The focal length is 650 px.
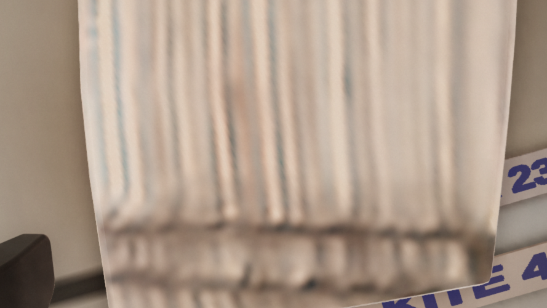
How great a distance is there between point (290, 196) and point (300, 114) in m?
0.015

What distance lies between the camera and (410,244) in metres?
0.123

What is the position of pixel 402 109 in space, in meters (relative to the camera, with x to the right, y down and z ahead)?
(0.023, -0.008, 0.119)

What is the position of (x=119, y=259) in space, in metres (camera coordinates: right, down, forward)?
(-0.030, 0.020, 0.125)

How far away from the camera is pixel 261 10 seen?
0.119 m

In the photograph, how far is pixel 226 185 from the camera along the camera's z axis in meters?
0.123

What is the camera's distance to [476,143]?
4.71 inches

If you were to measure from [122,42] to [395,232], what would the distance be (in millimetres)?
62

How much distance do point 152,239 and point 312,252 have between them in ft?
0.100

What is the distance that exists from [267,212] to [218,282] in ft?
0.055

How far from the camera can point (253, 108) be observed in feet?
0.395

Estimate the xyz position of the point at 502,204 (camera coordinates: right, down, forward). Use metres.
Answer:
(0.052, 0.012, 0.151)

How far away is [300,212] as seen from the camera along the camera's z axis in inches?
4.83

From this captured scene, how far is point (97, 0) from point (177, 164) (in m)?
0.034

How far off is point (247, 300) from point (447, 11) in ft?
0.214

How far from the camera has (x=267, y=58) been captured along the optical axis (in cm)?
12.0

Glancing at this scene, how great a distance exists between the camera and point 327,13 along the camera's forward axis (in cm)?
11.9

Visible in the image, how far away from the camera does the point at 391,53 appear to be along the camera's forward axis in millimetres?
119
